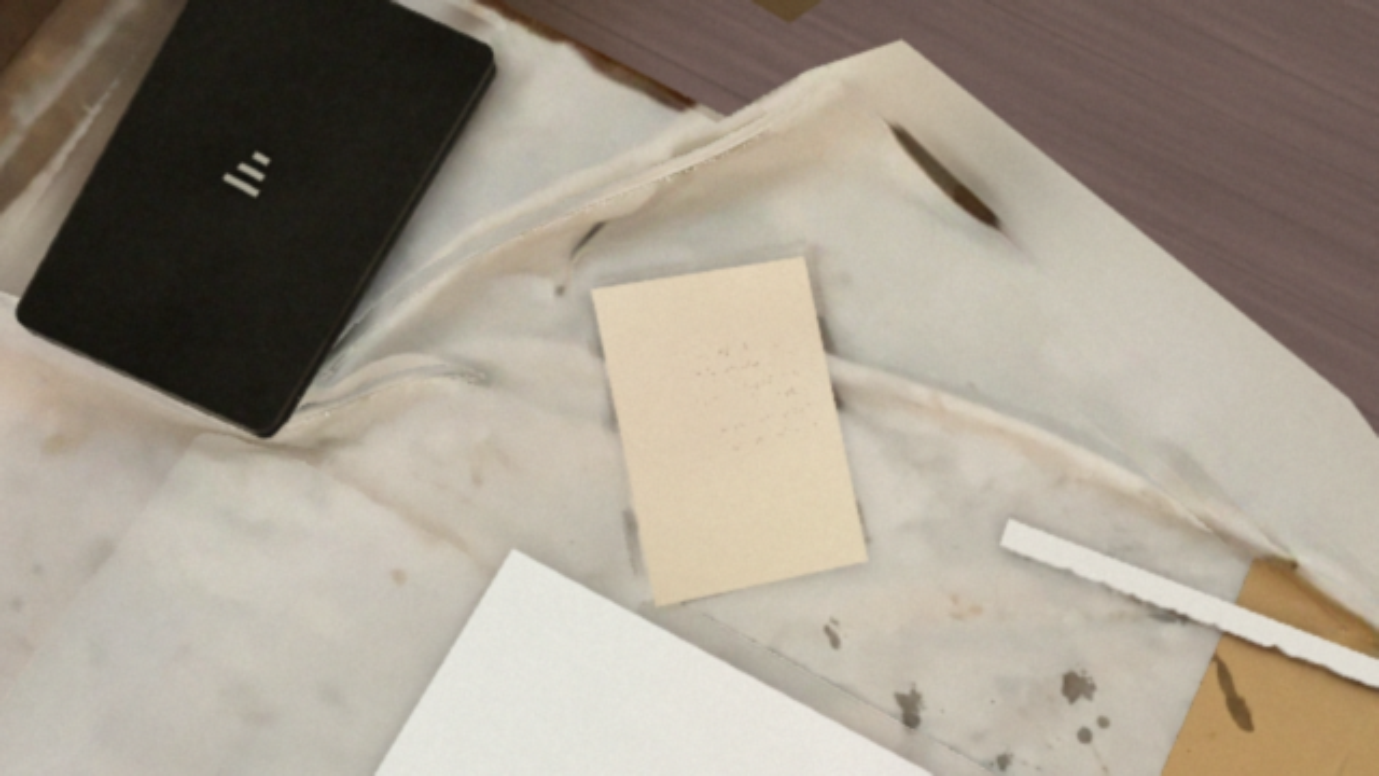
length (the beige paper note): 222 mm.
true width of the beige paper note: 147 mm.
